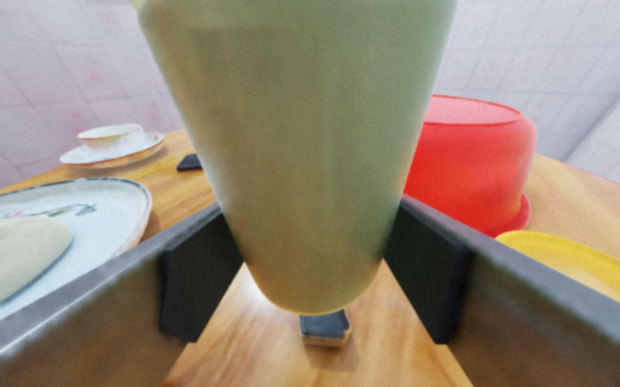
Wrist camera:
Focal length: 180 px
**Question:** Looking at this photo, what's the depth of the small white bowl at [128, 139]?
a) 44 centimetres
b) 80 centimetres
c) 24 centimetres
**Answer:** a) 44 centimetres

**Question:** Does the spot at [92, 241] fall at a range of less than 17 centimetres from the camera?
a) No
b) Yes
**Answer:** a) No

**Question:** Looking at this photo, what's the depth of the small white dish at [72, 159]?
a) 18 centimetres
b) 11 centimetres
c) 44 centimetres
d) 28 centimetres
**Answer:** c) 44 centimetres

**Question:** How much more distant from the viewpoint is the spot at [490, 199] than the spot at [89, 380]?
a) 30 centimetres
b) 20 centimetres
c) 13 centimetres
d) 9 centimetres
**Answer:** b) 20 centimetres

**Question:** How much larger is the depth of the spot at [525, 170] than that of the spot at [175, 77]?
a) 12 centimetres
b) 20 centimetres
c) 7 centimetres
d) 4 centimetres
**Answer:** b) 20 centimetres

